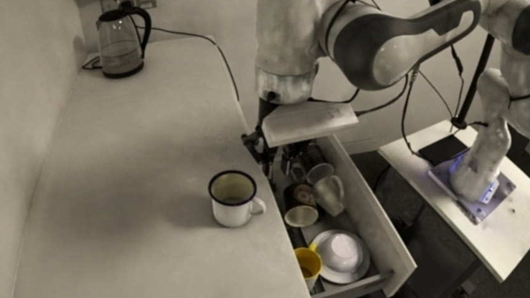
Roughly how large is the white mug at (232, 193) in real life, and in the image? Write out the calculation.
Physical size ~ 11.3 cm
Endpoints: (223, 171), (245, 222)
Size in pixels = sqrt((245 - 223)**2 + (222 - 171)**2) = 56 px
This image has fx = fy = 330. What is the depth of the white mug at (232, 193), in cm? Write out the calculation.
Depth = focal length * physical size / size in pixels = 330 * 11.3 / 56 = 66.6 cm
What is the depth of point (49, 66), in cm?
86.9
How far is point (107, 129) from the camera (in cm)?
89.5
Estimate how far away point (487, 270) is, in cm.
140.4
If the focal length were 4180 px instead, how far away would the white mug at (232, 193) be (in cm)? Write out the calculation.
Depth = focal length * physical size / size in pixels = 4180 * 11.3 / 56 = 843.5 cm
